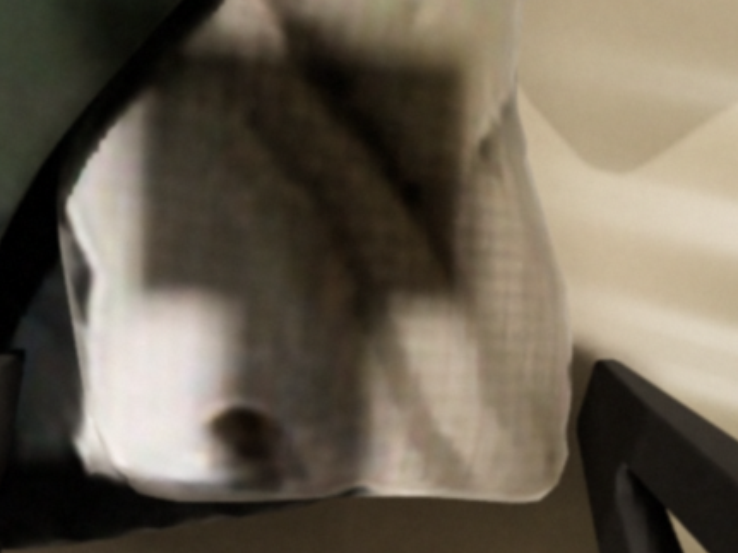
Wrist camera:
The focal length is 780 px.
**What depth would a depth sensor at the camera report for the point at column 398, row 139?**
3.9 inches

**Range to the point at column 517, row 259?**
4.4 inches

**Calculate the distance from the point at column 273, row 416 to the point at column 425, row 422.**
0.8 inches

